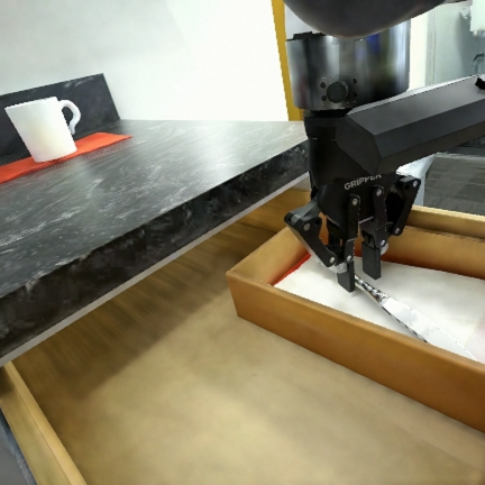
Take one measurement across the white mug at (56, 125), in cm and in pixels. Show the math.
Real span: about 8.8 cm
Edges: (20, 135), (77, 121)
Apparent span = sqrt((77 - 20)^2 + (135 - 121)^2) = 59 px
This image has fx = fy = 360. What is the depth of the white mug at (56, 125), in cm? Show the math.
Depth = focal length * real span / apparent span = 360 * 8.8 / 59 = 53.7 cm
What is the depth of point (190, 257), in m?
0.528
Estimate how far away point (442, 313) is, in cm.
33.1
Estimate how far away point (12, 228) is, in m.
0.333
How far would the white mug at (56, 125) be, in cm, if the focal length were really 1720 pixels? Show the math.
Depth = focal length * real span / apparent span = 1720 * 8.8 / 59 = 256.5 cm
